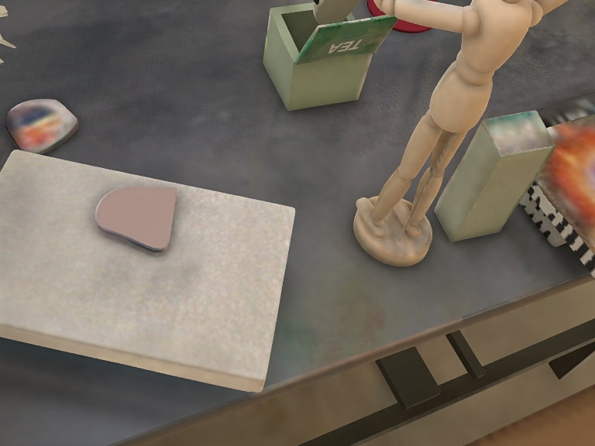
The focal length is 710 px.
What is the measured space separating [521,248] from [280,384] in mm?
274

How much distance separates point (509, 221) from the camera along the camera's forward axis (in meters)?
0.699

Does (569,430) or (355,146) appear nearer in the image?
(355,146)

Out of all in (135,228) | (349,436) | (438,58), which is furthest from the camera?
(349,436)

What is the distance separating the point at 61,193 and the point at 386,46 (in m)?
0.430

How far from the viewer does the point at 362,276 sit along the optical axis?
64.0cm

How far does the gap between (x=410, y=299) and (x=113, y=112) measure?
0.340 metres

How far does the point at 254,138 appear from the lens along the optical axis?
0.711 m

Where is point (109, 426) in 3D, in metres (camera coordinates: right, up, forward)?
(-0.141, -0.153, 0.535)

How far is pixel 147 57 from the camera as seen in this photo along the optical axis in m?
0.751

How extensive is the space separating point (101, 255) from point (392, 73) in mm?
414

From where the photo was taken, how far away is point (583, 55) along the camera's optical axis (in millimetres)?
857

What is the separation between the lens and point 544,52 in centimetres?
84.9

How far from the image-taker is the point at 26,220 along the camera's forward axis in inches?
20.84

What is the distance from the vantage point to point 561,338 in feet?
4.006

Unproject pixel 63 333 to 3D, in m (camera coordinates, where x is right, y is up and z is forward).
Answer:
(-0.158, -0.075, 0.482)

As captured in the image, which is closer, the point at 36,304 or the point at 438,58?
the point at 36,304
